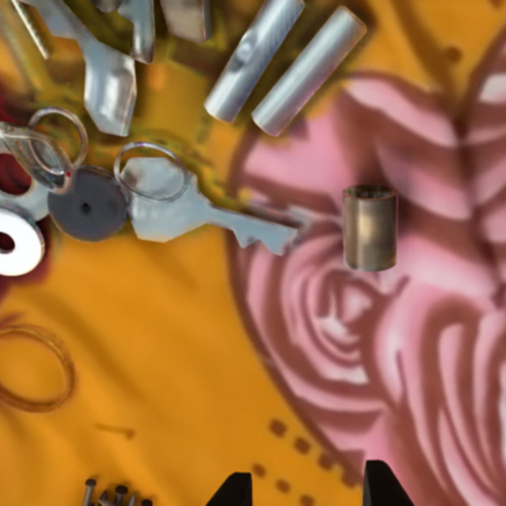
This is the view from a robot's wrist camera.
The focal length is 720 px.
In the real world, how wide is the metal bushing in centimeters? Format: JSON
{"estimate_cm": 1.5}
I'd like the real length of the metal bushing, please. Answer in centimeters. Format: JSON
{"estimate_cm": 2.5}
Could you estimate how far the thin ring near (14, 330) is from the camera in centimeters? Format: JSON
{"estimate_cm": 21.0}
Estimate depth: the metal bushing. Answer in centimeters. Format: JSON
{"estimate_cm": 18.7}
